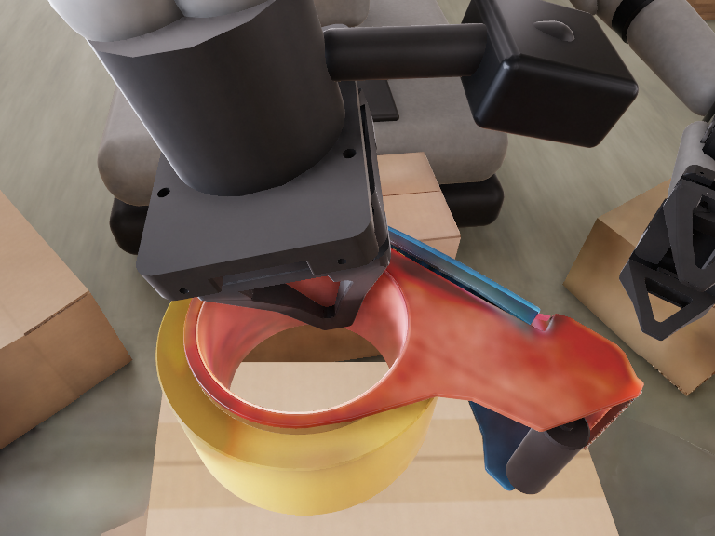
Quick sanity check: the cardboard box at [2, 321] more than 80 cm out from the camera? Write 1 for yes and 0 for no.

0

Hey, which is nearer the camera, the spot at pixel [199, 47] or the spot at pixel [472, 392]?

That's the spot at pixel [199, 47].

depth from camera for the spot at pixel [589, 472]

I'd say 30.8 cm.

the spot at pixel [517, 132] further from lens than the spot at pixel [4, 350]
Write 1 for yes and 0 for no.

0

